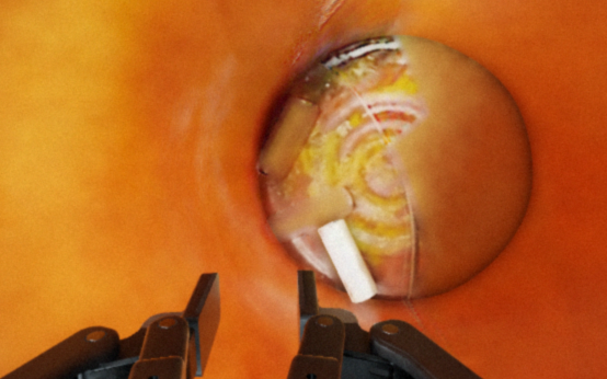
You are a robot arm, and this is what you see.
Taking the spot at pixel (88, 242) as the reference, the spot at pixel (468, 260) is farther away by 5 inches.
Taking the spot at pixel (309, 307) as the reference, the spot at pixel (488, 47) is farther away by 5 inches.
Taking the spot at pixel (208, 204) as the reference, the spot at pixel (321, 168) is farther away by 2 inches.
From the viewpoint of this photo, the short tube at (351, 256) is 11 inches away.
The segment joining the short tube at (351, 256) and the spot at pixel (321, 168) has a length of 3 inches.
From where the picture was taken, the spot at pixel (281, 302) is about 11 inches away.
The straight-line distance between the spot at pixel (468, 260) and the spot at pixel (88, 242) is 10 inches.
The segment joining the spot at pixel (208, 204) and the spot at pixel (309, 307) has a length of 6 inches.
